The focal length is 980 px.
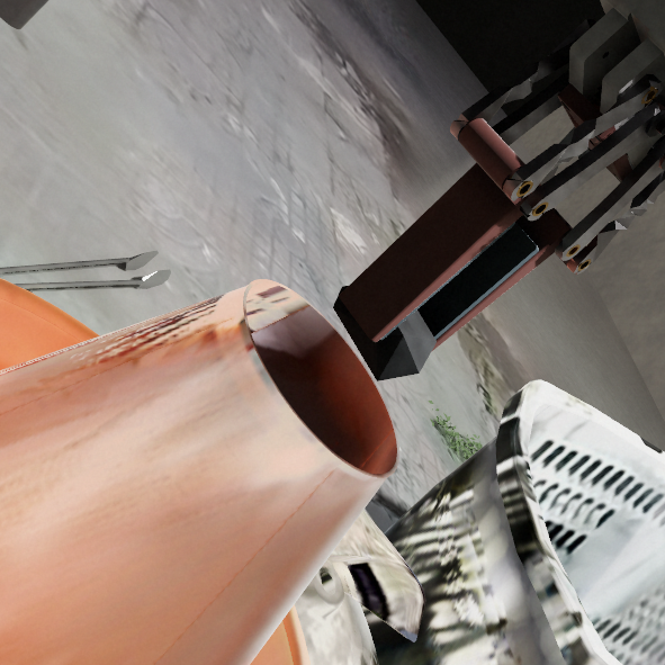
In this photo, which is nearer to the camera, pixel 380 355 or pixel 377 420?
pixel 380 355

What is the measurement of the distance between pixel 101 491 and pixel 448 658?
0.580m

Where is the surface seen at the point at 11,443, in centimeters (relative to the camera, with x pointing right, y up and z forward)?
(-10.9, -3.8, 33.0)

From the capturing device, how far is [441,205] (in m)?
0.318

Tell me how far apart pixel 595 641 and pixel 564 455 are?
28.1 cm

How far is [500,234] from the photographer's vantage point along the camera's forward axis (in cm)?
31.5

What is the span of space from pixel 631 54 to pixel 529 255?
3.17 inches

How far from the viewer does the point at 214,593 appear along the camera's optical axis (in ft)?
1.065

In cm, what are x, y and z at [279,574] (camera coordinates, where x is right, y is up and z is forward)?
(-1.8, -8.3, 33.5)

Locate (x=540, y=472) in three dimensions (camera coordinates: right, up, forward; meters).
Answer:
(0.204, -0.137, 0.958)

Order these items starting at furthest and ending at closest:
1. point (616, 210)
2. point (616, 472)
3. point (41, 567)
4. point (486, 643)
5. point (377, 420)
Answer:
point (616, 472)
point (486, 643)
point (377, 420)
point (616, 210)
point (41, 567)

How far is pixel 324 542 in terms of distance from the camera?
0.341m

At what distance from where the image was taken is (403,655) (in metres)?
0.875

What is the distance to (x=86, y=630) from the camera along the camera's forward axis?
0.317 meters

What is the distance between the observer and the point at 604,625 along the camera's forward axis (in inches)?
42.90

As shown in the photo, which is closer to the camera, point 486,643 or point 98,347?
point 98,347

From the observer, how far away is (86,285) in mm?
916

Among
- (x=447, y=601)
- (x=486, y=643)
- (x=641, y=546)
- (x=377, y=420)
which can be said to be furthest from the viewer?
(x=641, y=546)

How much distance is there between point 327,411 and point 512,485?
46.4cm

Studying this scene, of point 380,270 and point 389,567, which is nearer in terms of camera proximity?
point 380,270

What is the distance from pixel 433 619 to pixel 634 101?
0.662 metres

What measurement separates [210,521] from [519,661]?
50.8 cm

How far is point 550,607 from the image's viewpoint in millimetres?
727
